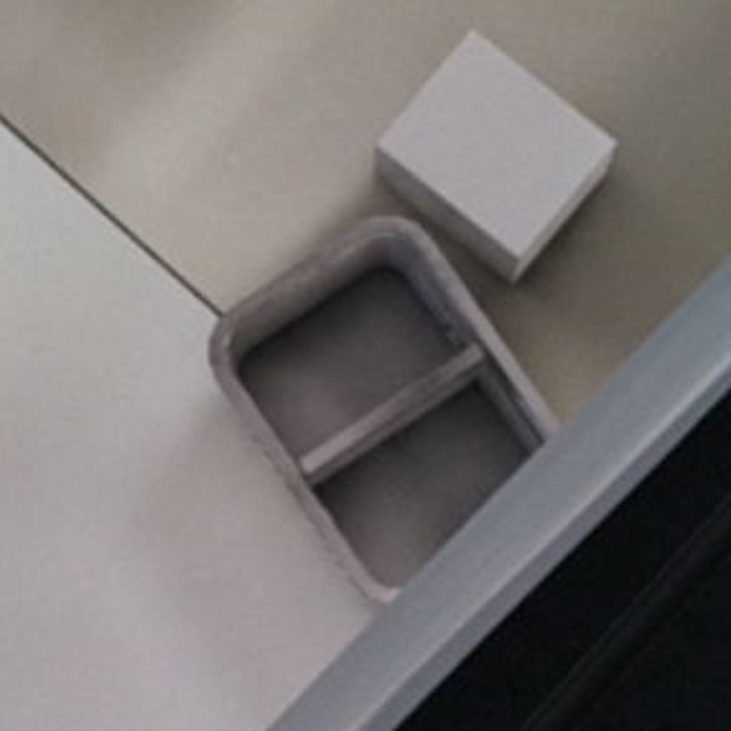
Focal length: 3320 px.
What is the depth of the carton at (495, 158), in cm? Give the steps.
True size ≈ 11.8 cm
Edges: (415, 94), (567, 216)
Size in the image = sqrt((567 - 415)^2 + (216 - 94)^2) = 195 px
Distance = focal length * true size / size in the image = 3320 * 11.8 / 195 = 200.9 cm
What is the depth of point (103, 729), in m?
2.030
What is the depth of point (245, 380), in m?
2.043
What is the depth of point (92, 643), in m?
2.037
